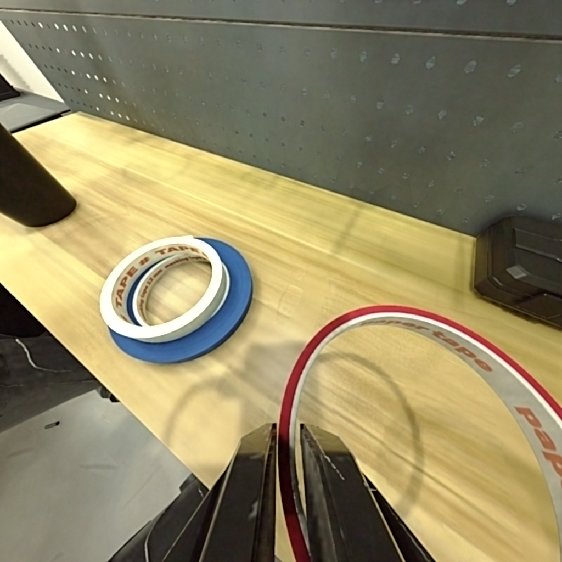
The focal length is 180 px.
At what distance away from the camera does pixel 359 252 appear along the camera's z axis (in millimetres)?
186

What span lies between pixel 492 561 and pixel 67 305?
0.326 m

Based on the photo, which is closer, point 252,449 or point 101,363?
point 252,449

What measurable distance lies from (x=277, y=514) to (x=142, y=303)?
6.67 inches

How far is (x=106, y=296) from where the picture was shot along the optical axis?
132mm

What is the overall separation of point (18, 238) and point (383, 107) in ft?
1.334

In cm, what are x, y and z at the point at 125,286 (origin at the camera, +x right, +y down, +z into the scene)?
(-13.0, 0.4, 14.8)

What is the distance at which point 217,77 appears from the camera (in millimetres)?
206

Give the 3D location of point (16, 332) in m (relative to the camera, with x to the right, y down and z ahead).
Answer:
(-0.988, 0.192, 0.662)

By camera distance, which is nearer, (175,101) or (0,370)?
(0,370)

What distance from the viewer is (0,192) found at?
0.567ft

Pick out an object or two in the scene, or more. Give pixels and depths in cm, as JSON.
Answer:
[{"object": "white tape roll", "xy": [130, 271], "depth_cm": 15.1}, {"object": "red tape roll", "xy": [484, 360], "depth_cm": 6.3}, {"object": "blue tape roll", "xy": [191, 347], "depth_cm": 12.8}]

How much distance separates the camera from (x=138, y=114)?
1.042 feet

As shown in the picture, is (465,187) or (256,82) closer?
(465,187)

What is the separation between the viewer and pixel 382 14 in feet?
0.402

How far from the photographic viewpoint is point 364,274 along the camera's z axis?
0.173 meters

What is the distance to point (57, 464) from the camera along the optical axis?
0.544 m

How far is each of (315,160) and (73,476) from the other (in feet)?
3.406
